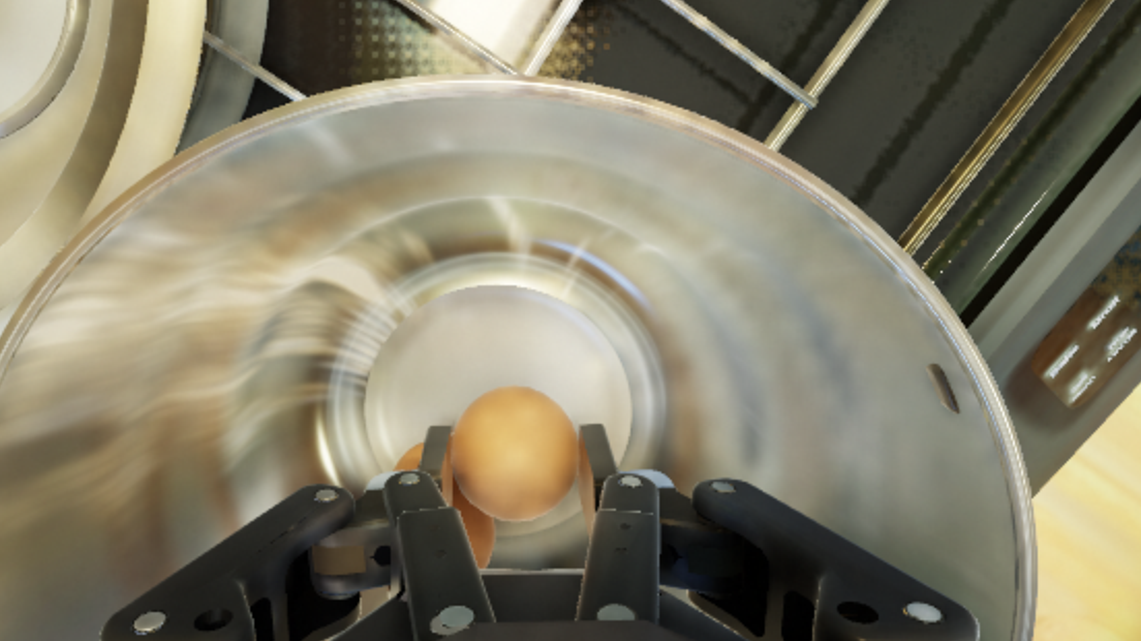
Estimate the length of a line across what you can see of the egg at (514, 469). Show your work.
Actual size ≈ 3.7 cm
Opposite edges: (514, 385), (514, 521)
Apparent size = 521 − 385 = 136 px
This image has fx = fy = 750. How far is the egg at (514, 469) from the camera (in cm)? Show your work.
Distance from the camera = focal length × actual size ÷ apparent size = 750 × 3.7 ÷ 136 = 20.4 cm
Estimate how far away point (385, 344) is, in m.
0.246
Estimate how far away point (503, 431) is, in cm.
19.6
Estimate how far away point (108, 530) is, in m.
0.175
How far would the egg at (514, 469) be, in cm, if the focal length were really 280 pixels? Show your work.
Distance from the camera = focal length × actual size ÷ apparent size = 280 × 3.7 ÷ 136 = 7.6 cm
